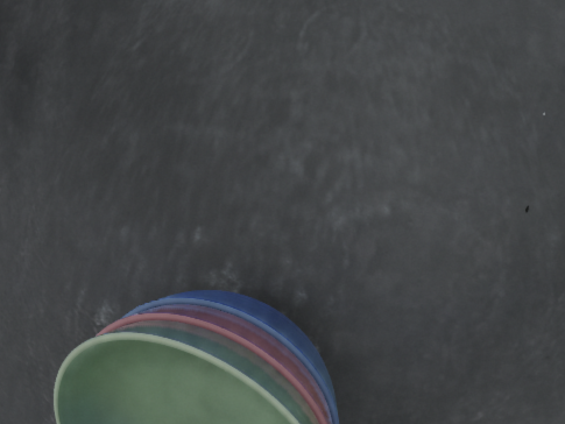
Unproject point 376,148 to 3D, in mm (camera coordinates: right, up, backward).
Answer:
(55, 38, -226)

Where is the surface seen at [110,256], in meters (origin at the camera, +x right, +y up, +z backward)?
(-0.131, -0.031, -0.276)

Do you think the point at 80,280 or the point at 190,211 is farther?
the point at 80,280

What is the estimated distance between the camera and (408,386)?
238 millimetres

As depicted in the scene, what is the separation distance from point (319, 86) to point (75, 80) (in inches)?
7.50

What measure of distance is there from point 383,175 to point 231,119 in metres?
0.101

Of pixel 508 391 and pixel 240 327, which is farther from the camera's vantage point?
pixel 508 391

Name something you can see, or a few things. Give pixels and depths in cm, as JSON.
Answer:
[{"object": "orange-pink bowl", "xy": [282, 358], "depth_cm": 16.1}, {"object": "green bowl", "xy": [197, 393], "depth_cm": 22.1}]

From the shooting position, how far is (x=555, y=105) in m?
0.197

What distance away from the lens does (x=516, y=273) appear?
0.702 ft

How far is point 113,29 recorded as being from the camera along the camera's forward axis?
25.6 centimetres

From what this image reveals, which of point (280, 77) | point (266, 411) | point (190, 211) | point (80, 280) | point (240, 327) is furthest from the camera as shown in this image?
point (80, 280)

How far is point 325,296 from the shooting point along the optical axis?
0.243 metres

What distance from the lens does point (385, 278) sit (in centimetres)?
23.3

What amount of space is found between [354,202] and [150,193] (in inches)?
5.44

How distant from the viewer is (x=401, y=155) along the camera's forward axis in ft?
0.733

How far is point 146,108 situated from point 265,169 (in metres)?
0.097

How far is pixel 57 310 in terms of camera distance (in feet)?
0.975
